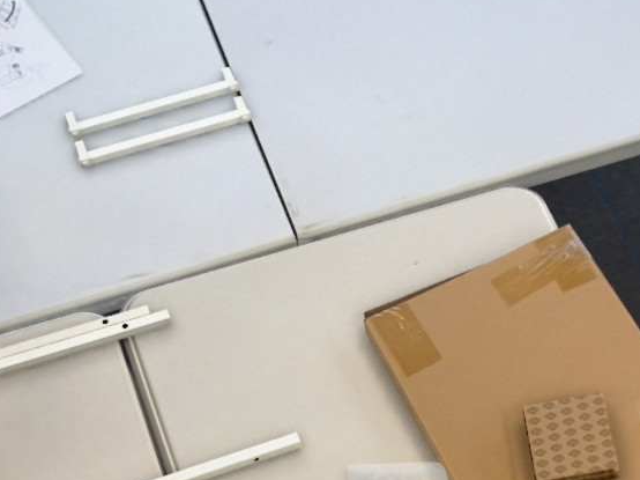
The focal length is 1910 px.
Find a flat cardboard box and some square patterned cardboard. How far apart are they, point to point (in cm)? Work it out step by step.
Flat cardboard box: at (447, 359), depth: about 242.6 cm
Square patterned cardboard: at (583, 440), depth: about 230.1 cm
Difference in the image plane: about 19.1 cm
Depth difference = 242.6 - 230.1 = 12.5 cm
Straight-line distance = sqrt(difference in the image plane^2 + depth difference^2) = sqrt(19.1^2 + 12.5^2) = 22.8 cm
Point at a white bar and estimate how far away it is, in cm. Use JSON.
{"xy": [42, 352], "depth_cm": 247.8}
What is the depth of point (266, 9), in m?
2.839
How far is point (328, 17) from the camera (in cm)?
282.7
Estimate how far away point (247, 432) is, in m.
2.424
